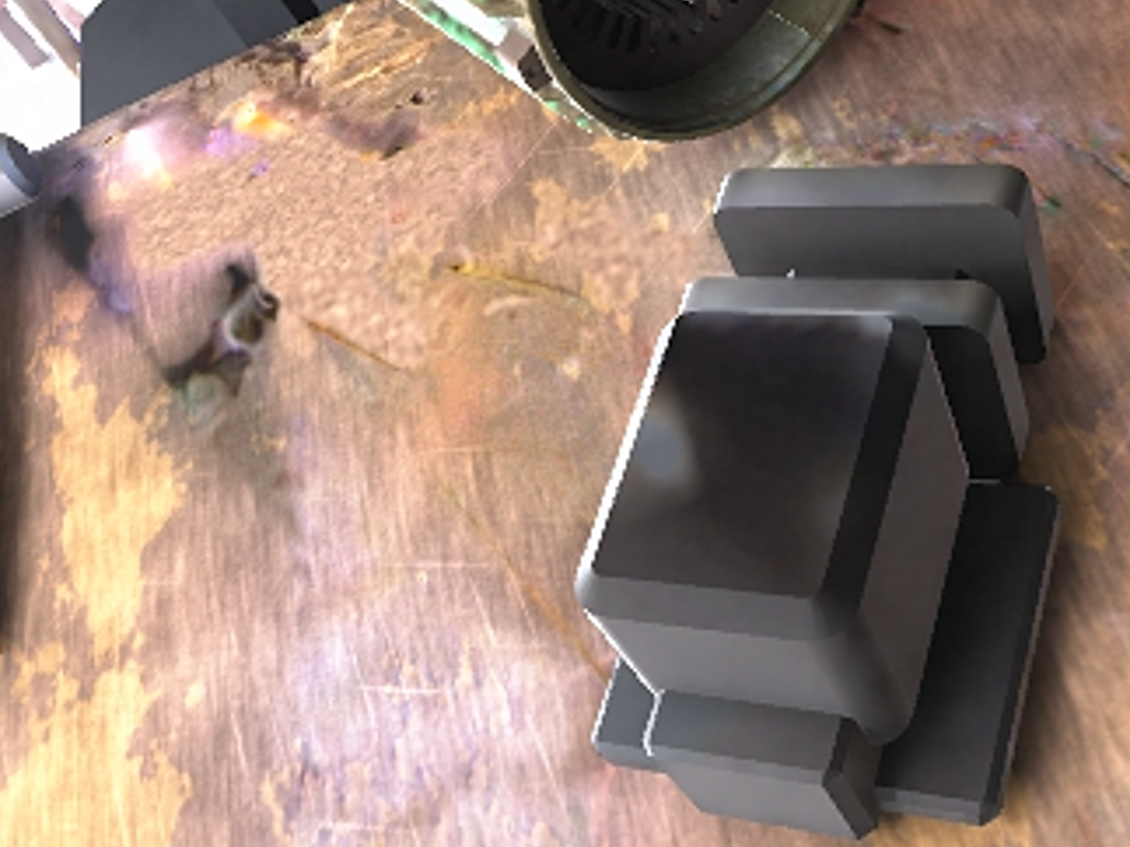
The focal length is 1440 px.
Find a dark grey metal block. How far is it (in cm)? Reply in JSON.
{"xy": [876, 621], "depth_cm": 36.9}
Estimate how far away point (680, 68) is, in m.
0.591
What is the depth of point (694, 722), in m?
0.406
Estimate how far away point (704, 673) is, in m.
0.394
